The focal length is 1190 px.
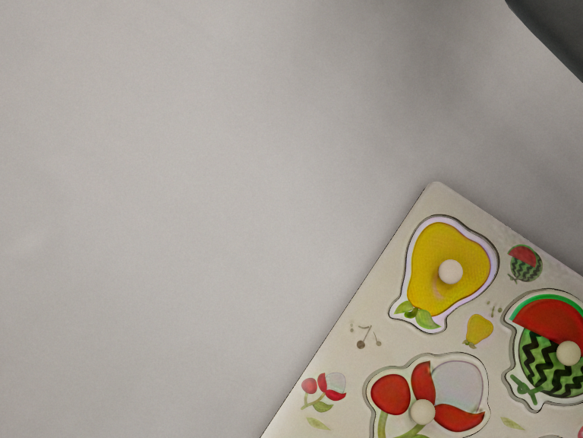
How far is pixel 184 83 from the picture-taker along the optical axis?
2.130ft

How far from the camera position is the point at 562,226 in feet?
2.143

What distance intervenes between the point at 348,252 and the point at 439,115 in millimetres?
92

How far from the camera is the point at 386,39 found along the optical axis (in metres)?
0.663

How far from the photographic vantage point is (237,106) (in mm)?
649

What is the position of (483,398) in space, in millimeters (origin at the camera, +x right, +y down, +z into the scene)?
(101, 94, 627)

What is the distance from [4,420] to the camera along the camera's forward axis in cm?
61.1

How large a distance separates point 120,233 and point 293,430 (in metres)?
0.137

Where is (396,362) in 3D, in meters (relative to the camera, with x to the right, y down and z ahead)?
(0.055, 0.075, 0.626)

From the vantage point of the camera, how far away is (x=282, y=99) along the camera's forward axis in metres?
0.652

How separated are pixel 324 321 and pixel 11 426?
0.559ft

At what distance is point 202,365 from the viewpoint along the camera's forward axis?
0.624 m

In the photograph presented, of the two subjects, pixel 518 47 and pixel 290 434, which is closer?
pixel 290 434

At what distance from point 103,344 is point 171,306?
4.0 centimetres

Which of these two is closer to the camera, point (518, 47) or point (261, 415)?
point (261, 415)

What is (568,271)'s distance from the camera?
0.642 m

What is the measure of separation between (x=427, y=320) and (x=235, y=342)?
0.102 metres

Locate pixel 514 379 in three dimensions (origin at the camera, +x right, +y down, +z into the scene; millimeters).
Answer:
(118, 85, 630)

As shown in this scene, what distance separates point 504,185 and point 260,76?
146 millimetres

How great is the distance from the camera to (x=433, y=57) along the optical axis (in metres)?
0.664
